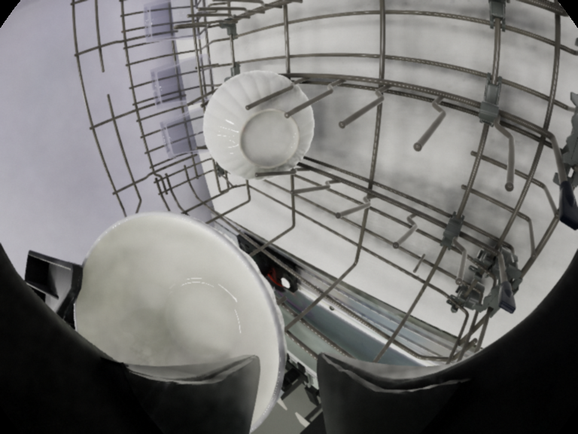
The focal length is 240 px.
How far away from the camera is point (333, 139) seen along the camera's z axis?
268mm

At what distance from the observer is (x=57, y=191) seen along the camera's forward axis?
1.257 ft

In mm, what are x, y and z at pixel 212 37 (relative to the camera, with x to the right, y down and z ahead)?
(-142, -333, 337)

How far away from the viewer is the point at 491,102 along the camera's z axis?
0.103 metres

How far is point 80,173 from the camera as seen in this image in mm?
420

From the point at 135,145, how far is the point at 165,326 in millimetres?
548

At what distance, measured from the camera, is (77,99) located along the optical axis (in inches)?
13.94

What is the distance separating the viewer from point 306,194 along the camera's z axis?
1.141 ft

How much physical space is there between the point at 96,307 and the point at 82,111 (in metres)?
0.557

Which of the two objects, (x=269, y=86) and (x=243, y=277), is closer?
(x=243, y=277)

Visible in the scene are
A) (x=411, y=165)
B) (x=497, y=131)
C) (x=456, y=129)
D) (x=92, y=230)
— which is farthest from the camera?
(x=92, y=230)

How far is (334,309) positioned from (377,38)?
0.430 meters

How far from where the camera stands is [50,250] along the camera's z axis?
1.286 feet

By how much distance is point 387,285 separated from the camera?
11.90 inches

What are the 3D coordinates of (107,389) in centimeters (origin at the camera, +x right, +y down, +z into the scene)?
(-1.8, 1.7, 1.4)

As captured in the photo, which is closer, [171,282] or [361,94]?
[171,282]

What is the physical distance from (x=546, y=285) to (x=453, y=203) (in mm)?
140

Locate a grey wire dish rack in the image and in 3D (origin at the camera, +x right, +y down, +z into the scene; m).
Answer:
[505, 289], at (0.119, 0.040, 0.088)
